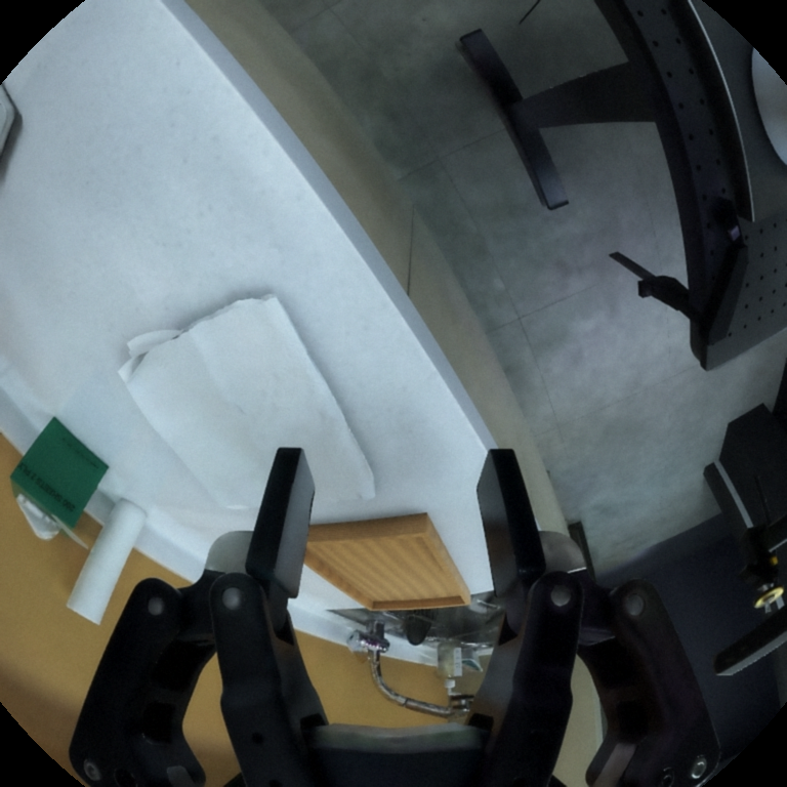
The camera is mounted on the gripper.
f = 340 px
Prompt: Which is closer to the end-of-arm tool, the white serviette at 234,379 or the wooden tray at 426,528?
Response: white serviette

Prompt: How far does the TCP still need to travel forward to reach the level of the spot at 306,294? (Unit: centimetres)
Response: 13

Prompt: In a straight line, how far is the spot at 256,361 from the fingertips? (Unit: centimetres)
Response: 17

